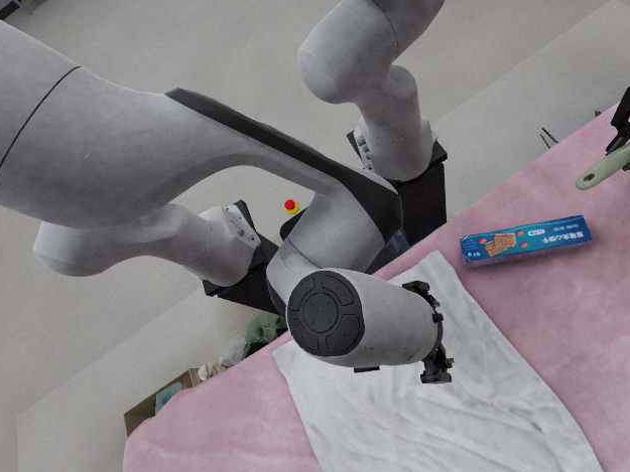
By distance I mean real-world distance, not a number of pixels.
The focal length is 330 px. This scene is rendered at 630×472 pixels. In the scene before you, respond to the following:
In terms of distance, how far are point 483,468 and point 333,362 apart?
1.485 feet

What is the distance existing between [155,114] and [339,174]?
0.503 ft

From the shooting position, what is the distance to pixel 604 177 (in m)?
0.482

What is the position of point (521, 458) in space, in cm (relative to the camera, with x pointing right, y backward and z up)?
(33.5, -50.1, -35.8)

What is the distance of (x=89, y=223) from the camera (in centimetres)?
24.3

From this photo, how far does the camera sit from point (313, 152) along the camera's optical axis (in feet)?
0.972

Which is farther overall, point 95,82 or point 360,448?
point 360,448

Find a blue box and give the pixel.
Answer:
(510, 243)

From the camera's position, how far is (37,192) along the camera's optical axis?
215 millimetres

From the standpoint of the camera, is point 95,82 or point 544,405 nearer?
point 95,82

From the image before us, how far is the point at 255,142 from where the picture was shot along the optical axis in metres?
0.268

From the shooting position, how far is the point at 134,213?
25.0 cm

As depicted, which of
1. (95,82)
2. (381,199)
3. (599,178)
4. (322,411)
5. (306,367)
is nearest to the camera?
(95,82)

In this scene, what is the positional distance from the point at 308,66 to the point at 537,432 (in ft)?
2.176

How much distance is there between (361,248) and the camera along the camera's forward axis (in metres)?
0.331

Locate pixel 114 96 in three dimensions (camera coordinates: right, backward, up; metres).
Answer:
(-0.132, -0.229, 0.094)

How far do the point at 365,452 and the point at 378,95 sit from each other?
2.032ft

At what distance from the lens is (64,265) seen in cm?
50.6
